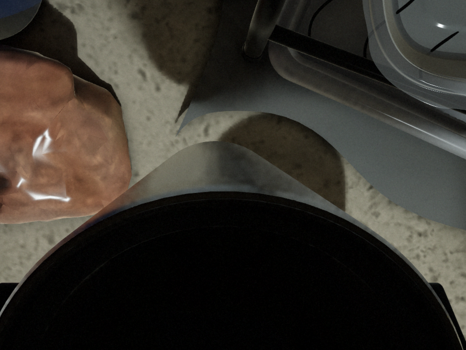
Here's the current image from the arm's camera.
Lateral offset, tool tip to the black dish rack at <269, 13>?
My estimate is 0.028 metres right.
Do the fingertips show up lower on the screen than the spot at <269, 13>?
Yes.
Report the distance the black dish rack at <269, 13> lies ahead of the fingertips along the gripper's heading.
0.180 metres in the pointing direction.
